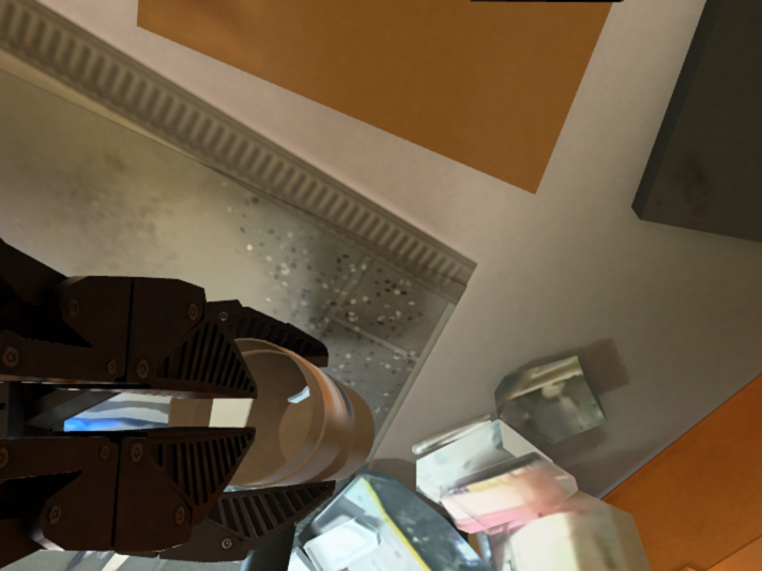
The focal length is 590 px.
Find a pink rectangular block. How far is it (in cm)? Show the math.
Position in the image: (475, 509)
Edges: (447, 511), (567, 471)
Size in the image = sqrt((567 - 447)**2 + (511 - 471)**2) = 126 px
Actual size ~ 8.9 cm
Distance = focal length * actual size / size in the image = 590 * 8.9 / 126 = 41.7 cm
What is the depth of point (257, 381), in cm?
28.6
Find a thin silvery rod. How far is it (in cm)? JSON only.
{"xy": [447, 436], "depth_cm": 42.2}
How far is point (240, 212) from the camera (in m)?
0.318
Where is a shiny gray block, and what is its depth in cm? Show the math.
Position in the image: (526, 395)
Edges: (500, 420), (593, 387)
Size in the image = sqrt((593 - 500)**2 + (420 - 387)**2) = 99 px
Actual size ~ 6.4 cm
Distance = focal length * actual size / size in the image = 590 * 6.4 / 99 = 38.1 cm
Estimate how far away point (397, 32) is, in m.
0.268
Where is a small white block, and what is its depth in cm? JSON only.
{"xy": [356, 530], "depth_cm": 45.4}
